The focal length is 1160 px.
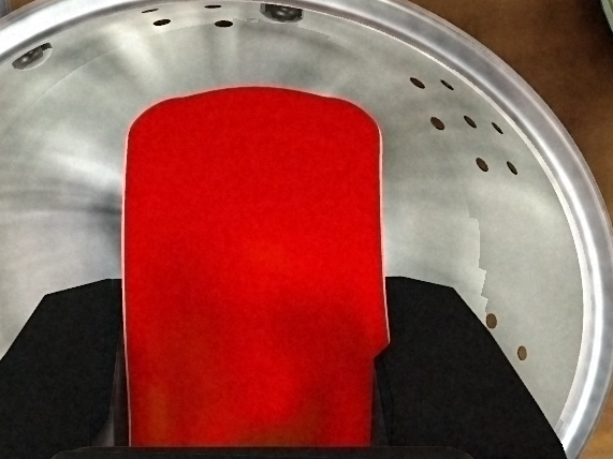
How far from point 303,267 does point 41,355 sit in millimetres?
28

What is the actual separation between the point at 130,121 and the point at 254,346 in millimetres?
57

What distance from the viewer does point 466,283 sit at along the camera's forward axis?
0.17 meters

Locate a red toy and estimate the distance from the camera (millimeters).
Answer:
(287, 331), 119 millimeters

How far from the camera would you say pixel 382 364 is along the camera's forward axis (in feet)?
0.40

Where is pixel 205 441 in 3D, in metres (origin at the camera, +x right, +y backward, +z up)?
(-0.011, -0.123, -0.023)

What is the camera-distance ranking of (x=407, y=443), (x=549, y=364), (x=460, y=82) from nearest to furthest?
(x=407, y=443) → (x=460, y=82) → (x=549, y=364)

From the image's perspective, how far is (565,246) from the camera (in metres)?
0.15

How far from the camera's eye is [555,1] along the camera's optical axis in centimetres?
17.0

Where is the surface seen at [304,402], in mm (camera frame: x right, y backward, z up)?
(0, -122, -18)

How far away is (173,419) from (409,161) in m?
0.06

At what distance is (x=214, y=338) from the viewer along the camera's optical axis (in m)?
0.12

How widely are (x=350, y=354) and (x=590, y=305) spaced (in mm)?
39

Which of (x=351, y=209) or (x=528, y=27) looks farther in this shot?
(x=528, y=27)

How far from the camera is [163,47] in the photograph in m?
0.15

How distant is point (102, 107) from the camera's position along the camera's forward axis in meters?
0.16

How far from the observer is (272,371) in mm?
120

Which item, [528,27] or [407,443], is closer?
[407,443]
